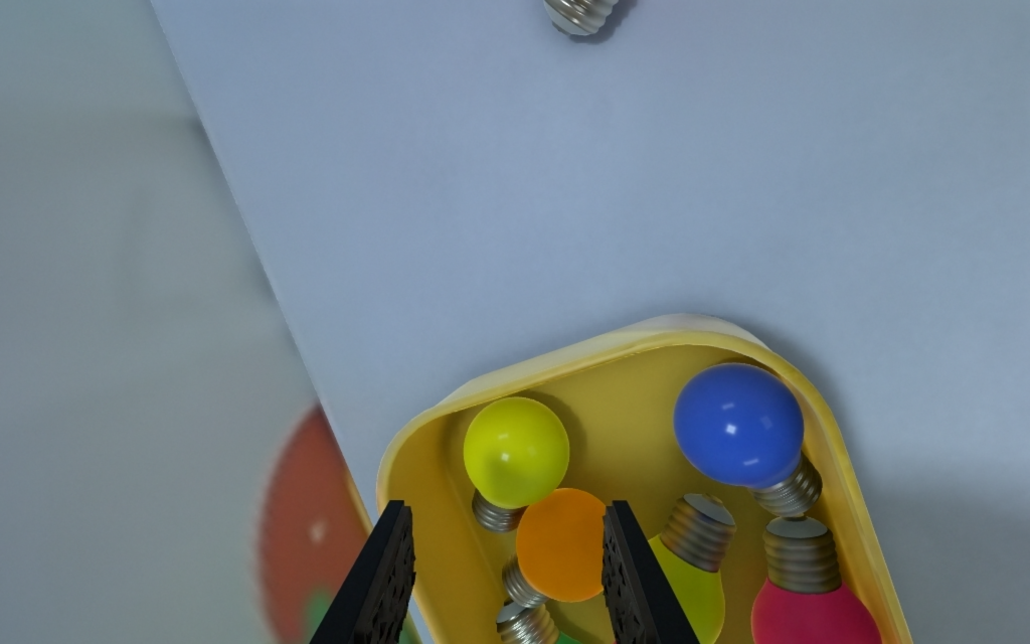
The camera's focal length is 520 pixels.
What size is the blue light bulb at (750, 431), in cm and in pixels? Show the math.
Real size ≈ 6.0 cm
Opposite edges: (681, 391), (817, 470)
Apparent size = sqrt((817 - 681)^2 + (470 - 391)^2) = 157 px
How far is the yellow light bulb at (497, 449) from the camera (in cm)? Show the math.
Real size ≈ 4.1 cm
Opposite edges: (470, 422), (546, 498)
Apparent size = sqrt((546 - 470)^2 + (498 - 422)^2) = 107 px
Distance from the camera = focal length * real size / apparent size = 520 * 4.1 / 107 = 19.9 cm
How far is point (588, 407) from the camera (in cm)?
22.5
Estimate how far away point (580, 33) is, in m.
0.18
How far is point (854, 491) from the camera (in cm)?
15.5
